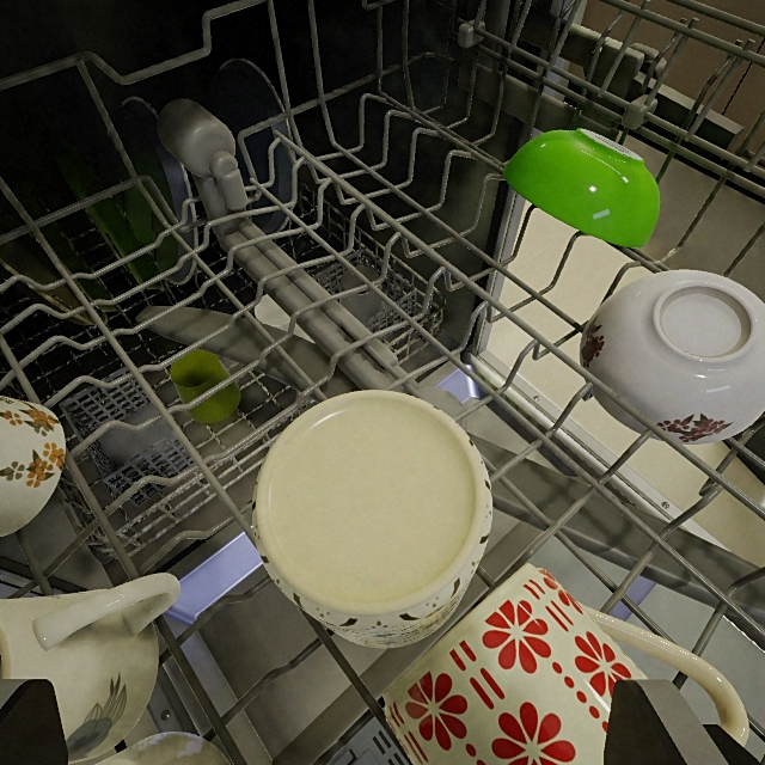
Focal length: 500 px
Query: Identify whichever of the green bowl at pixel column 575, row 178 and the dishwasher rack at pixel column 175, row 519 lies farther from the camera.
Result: dishwasher rack
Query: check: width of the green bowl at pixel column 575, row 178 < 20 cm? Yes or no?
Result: yes
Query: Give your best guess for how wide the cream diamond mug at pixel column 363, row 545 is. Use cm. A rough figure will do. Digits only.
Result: 8
